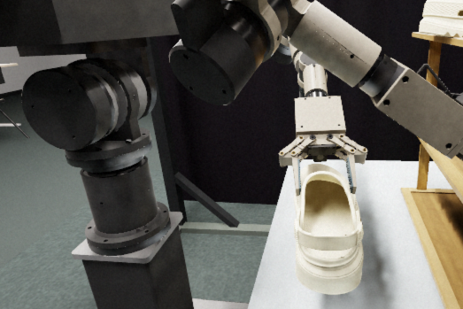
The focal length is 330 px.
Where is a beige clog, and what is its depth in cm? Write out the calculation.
Pixel: (327, 243)
Endpoints: (293, 229), (362, 229)
Size in pixels = 362 - 293 = 69 px
Actual size ≈ 8.6 cm
Depth = focal length × actual size / size in pixels = 330 × 8.6 / 69 = 41.1 cm
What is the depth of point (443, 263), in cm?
56.9
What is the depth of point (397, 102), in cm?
27.3
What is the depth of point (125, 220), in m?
0.522
